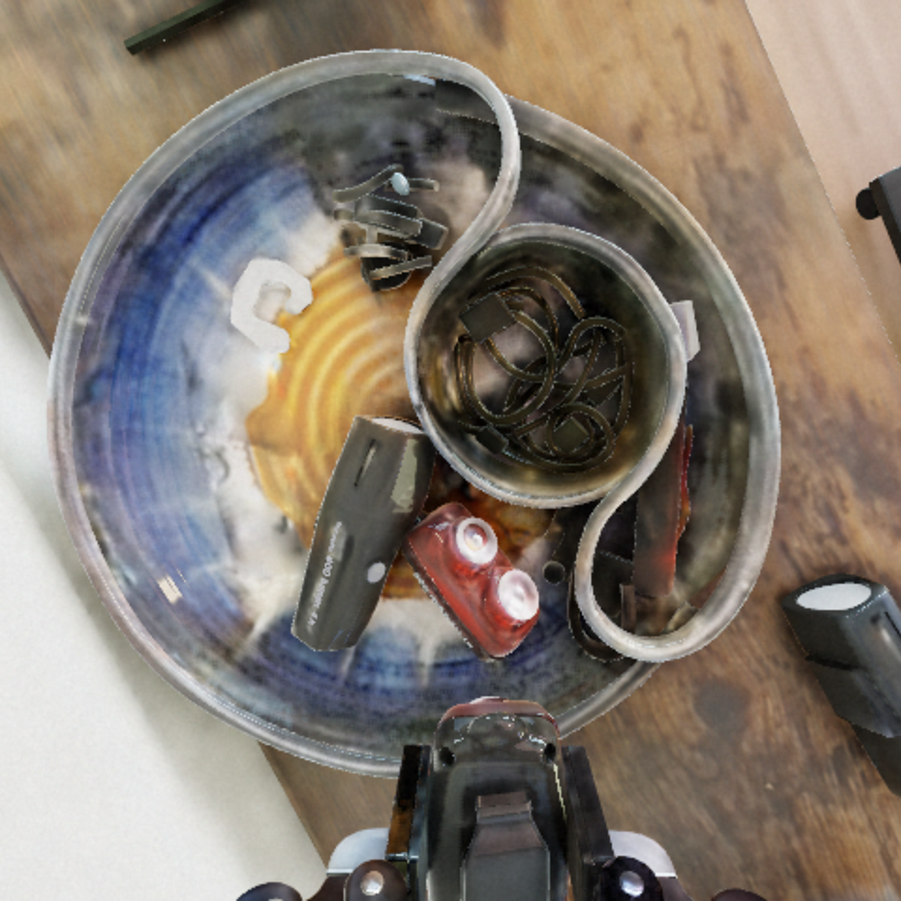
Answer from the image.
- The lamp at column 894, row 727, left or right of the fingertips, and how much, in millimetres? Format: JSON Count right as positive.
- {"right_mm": 166}
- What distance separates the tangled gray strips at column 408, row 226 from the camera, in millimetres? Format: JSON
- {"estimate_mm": 207}
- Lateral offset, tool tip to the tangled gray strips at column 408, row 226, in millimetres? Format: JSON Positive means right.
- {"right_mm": -31}
